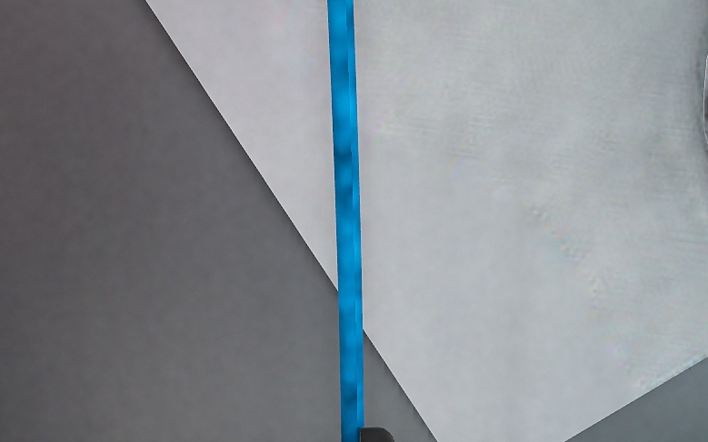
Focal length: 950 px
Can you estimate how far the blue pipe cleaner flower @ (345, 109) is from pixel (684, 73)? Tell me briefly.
~0.074 m
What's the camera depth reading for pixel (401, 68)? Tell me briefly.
Close to 0.146 m.
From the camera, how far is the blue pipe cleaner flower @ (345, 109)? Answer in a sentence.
The depth is 0.097 m.
